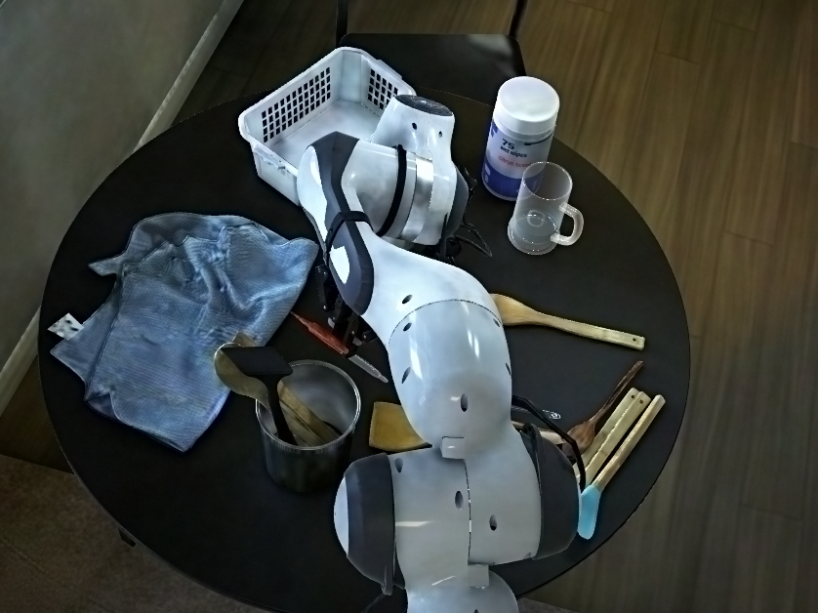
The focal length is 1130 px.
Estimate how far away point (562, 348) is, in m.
1.906
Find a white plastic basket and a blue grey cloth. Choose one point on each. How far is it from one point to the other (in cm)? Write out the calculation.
White plastic basket: pixel (278, 152), depth: about 201.8 cm
Blue grey cloth: pixel (117, 348), depth: about 173.6 cm
Gap in the image plane: about 38.7 cm
Depth gap = 201.8 - 173.6 = 28.2 cm
Straight-line distance = sqrt(gap in the image plane^2 + depth gap^2) = sqrt(38.7^2 + 28.2^2) = 47.9 cm
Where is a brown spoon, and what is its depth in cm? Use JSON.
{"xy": [584, 441], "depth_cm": 179.4}
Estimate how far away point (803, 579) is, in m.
2.594
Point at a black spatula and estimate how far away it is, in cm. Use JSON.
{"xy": [265, 361], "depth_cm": 149.5}
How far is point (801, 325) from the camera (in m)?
2.996
